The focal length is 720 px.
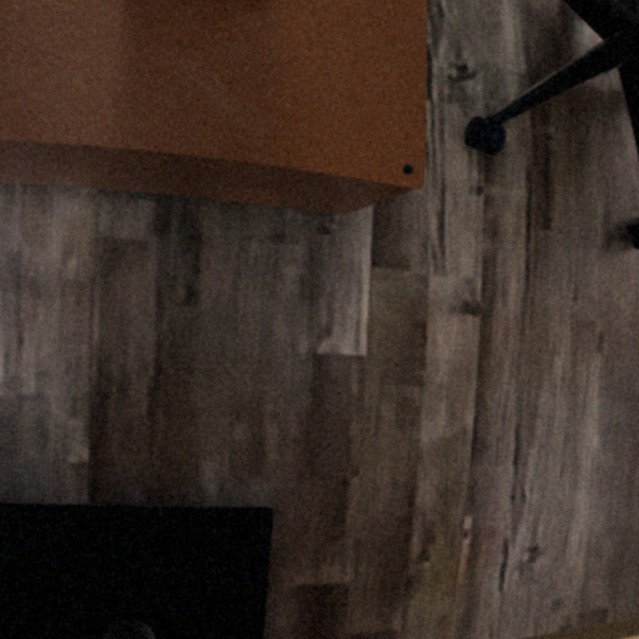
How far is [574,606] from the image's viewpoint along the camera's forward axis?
121.7cm

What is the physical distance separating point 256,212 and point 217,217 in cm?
5.6

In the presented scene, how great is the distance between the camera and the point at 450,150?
1.117 metres

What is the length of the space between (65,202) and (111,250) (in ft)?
0.295

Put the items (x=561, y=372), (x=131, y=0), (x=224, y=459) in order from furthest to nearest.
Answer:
(x=561, y=372)
(x=224, y=459)
(x=131, y=0)

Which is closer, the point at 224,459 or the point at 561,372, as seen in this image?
the point at 224,459

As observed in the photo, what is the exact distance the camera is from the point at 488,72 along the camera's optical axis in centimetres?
114.9

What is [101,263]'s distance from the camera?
920 mm

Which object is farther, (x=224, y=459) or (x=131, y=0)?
(x=224, y=459)

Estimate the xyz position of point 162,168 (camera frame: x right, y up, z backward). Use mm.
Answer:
(-165, 165, -750)

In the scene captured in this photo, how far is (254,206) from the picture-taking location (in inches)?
39.29

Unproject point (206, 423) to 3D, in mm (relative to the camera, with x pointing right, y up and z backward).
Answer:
(-154, -142, -969)

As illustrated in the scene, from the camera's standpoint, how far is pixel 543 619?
3.901 ft

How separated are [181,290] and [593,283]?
2.380 feet

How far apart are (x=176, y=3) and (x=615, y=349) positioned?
3.127 feet

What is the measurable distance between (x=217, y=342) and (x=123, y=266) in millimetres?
165

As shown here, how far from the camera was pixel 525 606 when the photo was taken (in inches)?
46.17

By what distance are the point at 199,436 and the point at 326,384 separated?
0.652ft

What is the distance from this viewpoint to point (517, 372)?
1158 mm

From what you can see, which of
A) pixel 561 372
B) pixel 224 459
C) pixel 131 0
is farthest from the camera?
pixel 561 372

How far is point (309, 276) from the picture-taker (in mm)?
1026

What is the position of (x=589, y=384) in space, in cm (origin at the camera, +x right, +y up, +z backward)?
(48.2, -10.5, -121.8)
